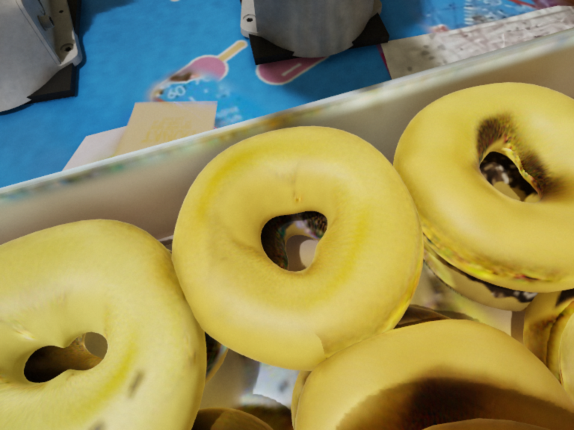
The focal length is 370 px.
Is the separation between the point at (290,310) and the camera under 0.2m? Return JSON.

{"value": true}

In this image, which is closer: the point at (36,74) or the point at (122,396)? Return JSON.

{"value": "point at (122,396)"}

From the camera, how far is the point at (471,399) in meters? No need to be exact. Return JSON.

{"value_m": 0.09}

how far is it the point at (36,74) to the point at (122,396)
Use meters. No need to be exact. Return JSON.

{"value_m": 0.47}

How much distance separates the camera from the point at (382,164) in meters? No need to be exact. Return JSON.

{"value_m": 0.12}

